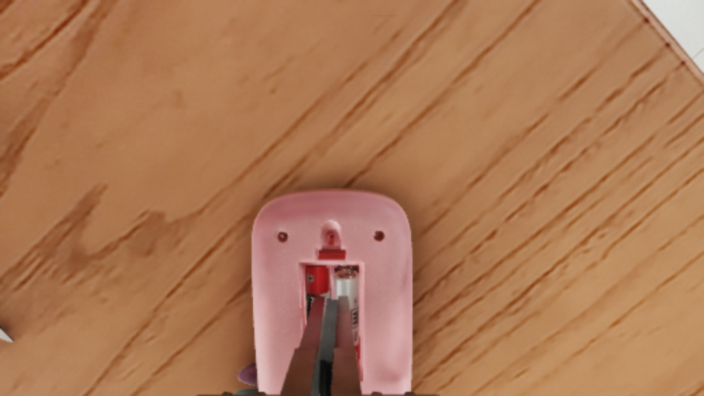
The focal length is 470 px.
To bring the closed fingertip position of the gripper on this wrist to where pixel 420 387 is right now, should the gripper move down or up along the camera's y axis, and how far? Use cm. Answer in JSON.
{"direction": "down", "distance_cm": 4.6}

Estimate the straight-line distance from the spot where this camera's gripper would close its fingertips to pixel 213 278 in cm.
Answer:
6.3

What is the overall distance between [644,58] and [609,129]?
1.20 inches

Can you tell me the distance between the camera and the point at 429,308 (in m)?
0.216

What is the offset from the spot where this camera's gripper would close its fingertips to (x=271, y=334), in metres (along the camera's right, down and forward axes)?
(-0.025, 0.010, 0.009)

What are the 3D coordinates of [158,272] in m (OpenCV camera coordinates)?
(-0.087, 0.034, 0.210)

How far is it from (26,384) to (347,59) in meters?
0.215

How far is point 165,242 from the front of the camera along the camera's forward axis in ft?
0.679

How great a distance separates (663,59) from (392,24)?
4.38 inches

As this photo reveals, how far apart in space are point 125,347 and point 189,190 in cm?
8.4

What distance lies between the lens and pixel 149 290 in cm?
21.2

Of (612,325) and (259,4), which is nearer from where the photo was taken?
(259,4)

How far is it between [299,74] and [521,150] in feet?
0.324

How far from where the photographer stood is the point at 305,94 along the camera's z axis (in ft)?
0.629

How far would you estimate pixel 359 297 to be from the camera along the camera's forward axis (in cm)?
19.8

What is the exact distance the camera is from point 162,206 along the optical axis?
203 mm

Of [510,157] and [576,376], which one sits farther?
[576,376]

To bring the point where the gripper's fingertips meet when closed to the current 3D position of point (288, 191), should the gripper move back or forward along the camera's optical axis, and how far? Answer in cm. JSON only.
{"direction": "forward", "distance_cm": 1.9}

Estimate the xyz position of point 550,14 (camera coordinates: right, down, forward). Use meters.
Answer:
(0.079, -0.073, 0.185)

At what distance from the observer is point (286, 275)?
7.28 inches

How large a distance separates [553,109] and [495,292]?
0.277 feet

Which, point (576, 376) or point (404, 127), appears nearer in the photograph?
point (404, 127)

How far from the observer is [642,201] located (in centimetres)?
20.4

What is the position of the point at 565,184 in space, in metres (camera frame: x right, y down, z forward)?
(0.093, -0.006, 0.202)

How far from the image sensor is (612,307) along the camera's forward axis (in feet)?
0.709
